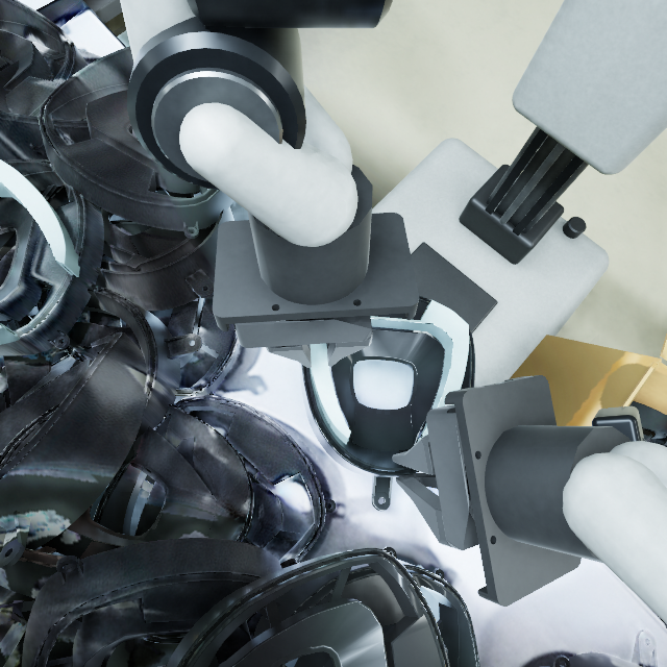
If you measured straight from point (275, 133) to the pale curved insert at pixel (456, 361) with a ruler, what would you get?
22.6 centimetres
If you measured straight from point (402, 450) to point (445, 411) with a ruler, what would you get?
11.1 centimetres
If you measured straight from point (0, 471) to point (206, 223) with a ruler, what would you get?
18.7 centimetres
If you measured straight from point (582, 410) to point (460, 168) with a ruler, what would you get?
60.6 centimetres
Could you estimate how far the pale curved insert at pixel (456, 361) is from the camera?
34.8 centimetres
i need the depth for point (206, 223)
33.8 centimetres
